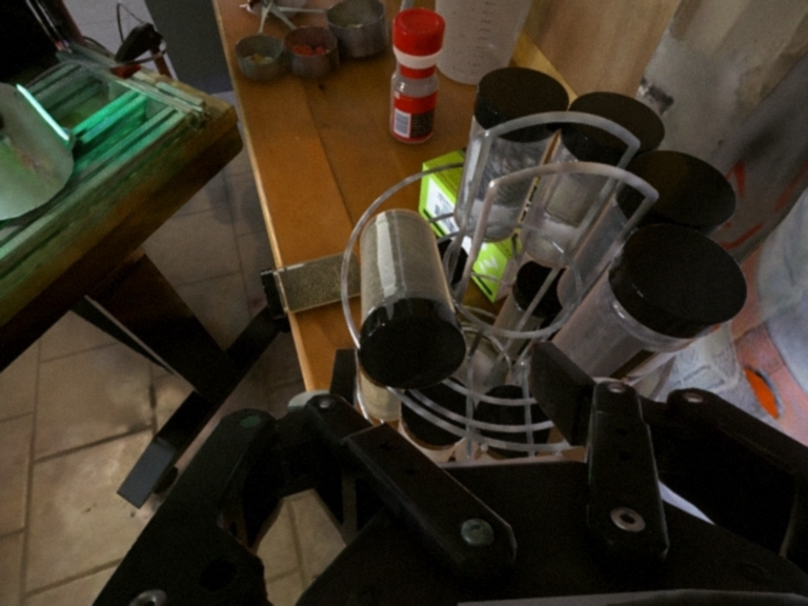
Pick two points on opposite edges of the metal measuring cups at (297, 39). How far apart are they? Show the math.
True size ≈ 19.8 cm
Edges: (239, 39), (388, 39)
Size in the image = 388 − 239 = 149 px
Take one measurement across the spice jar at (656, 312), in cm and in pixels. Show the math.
True size ≈ 4.1 cm
Edges: (608, 268), (691, 343)
Size in the image = √((691 − 608)² + (343 − 268)²) = 112 px
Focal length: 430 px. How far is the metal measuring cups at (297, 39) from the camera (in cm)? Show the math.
Depth = focal length × true size ÷ size in the image = 430 × 19.8 ÷ 149 = 57.1 cm
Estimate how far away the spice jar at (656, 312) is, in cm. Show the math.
Depth = focal length × true size ÷ size in the image = 430 × 4.1 ÷ 112 = 15.7 cm
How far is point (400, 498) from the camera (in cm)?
7.8
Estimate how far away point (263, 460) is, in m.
0.106
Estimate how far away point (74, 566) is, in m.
1.038
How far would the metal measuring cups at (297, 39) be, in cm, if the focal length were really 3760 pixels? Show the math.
Depth = focal length × true size ÷ size in the image = 3760 × 19.8 ÷ 149 = 499.7 cm
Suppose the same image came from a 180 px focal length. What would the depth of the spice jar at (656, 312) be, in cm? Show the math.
Depth = focal length × true size ÷ size in the image = 180 × 4.1 ÷ 112 = 6.6 cm
